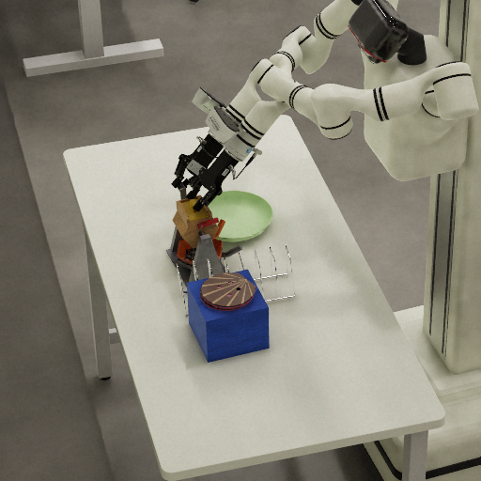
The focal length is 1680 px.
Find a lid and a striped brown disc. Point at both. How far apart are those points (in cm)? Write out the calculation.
Lid: at (187, 207), depth ≈ 379.0 cm
Striped brown disc: at (211, 297), depth ≈ 357.3 cm
Offset in the image plane ≈ 20.5 cm
Depth offset = 379.0 − 357.3 = 21.7 cm
Total distance = √(offset in the image plane² + depth offset²) = √(20.5² + 21.7²) = 29.9 cm
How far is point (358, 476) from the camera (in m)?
4.35
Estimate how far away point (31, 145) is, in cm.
561.9
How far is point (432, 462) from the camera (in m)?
4.08
